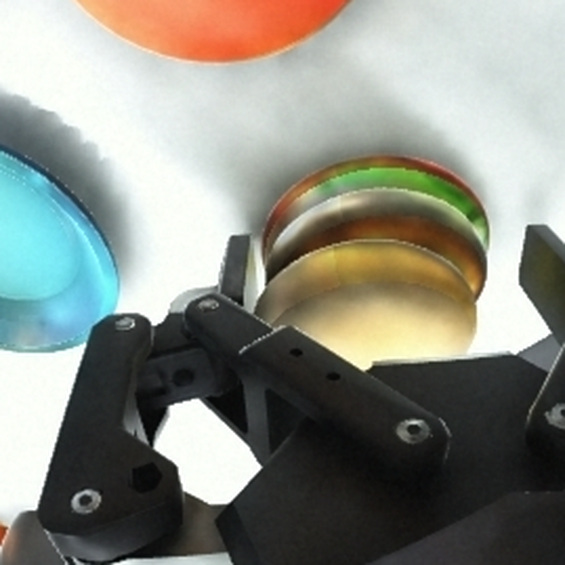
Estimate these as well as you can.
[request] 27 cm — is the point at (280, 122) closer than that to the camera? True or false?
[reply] True
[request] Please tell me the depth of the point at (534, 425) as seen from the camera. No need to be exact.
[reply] 8 cm
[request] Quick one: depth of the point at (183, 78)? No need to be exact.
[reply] 13 cm
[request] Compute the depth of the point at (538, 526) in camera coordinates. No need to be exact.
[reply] 4 cm
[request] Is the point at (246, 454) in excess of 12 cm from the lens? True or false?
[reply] True
